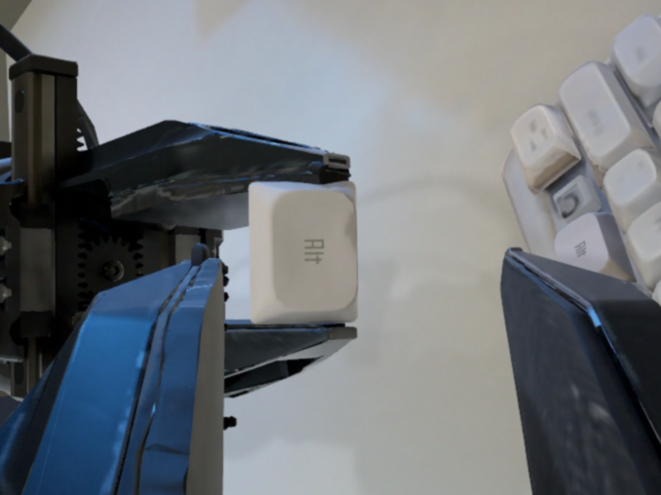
Camera-to-point at x=573, y=98 range?
[A] 10.0cm
[B] 15.5cm
[C] 24.0cm
[C] 24.0cm
Depth reading at the white keycap at x=323, y=286?
[A] 12.9cm
[B] 6.8cm
[A] 12.9cm
Order the point at x=582, y=102 and the point at x=259, y=280 by distance to the camera: which is closest?
[A] the point at x=259, y=280
[B] the point at x=582, y=102
[A] the point at x=259, y=280
